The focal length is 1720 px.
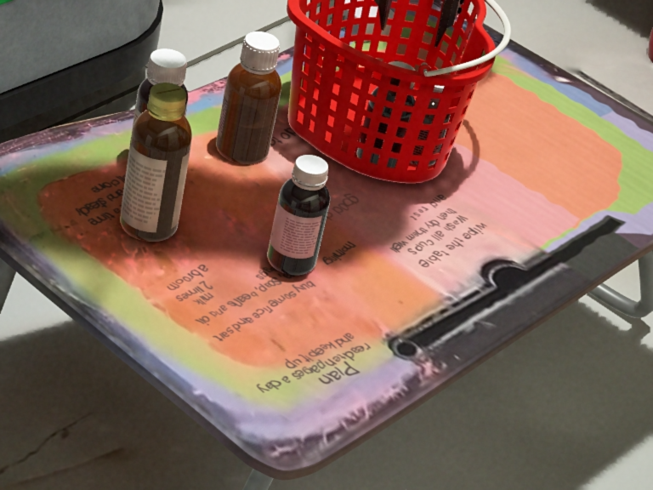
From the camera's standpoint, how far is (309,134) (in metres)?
1.578

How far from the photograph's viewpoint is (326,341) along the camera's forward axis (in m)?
1.370

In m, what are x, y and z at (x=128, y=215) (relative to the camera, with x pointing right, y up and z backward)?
(-0.163, 0.024, -1.420)

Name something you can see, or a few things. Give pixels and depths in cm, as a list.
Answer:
- brown bottle gold cap (151, 159): 137.8 cm
- amber bottle white cap (241, 145): 152.9 cm
- red plastic basket (322, 120): 155.4 cm

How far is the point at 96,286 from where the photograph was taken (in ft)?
4.501

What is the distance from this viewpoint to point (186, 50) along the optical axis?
2.163m

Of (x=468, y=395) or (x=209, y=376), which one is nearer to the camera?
(x=209, y=376)

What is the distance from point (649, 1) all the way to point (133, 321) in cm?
138.3

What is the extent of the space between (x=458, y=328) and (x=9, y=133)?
743 mm

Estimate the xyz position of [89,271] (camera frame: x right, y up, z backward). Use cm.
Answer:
(-19.0, -2.2, -138.5)

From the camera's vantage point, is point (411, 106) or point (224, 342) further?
point (411, 106)

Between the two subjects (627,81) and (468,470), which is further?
(627,81)

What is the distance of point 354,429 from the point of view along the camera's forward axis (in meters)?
1.295

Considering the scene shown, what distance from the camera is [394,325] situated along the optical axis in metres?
1.402

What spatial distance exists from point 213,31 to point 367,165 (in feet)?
2.333

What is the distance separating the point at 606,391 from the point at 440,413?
0.196 meters

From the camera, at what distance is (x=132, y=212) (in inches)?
55.72

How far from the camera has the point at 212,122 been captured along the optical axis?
1587mm
